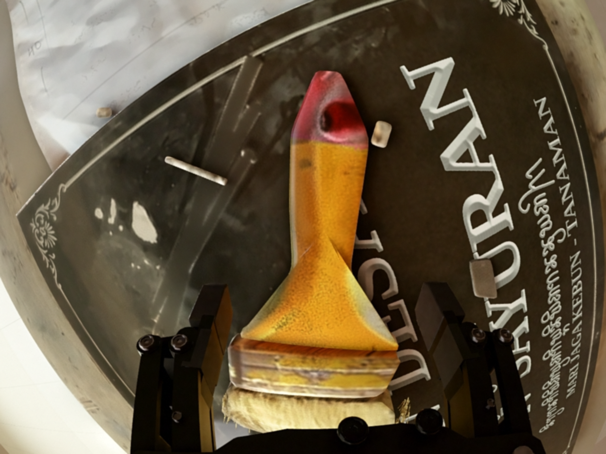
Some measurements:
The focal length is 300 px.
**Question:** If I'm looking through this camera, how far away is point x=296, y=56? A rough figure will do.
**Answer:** 5in

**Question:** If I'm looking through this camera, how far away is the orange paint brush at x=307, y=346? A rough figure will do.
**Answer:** 6in

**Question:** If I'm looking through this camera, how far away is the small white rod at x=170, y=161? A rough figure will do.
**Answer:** 6in

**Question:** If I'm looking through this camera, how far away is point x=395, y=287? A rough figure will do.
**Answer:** 6in

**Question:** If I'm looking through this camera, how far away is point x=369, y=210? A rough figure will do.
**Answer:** 6in

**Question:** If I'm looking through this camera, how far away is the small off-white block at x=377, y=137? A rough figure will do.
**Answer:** 5in

